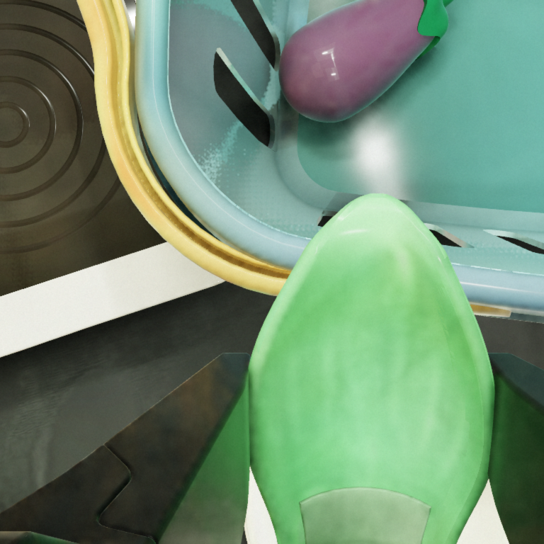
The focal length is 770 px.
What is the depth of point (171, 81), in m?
0.18
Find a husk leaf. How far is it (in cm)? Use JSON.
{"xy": [414, 465], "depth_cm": 11.1}
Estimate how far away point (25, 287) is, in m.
0.27
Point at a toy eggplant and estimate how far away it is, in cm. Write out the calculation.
Position in the image: (355, 59)
Edge pixels: (340, 6), (392, 84)
Span in the image = sqrt((392 - 340)^2 + (84 - 6)^2) = 94 px
True span: about 3.3 cm
Depth = focal length * true span / span in the image = 770 * 3.3 / 94 = 27.0 cm
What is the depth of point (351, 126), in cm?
30.5
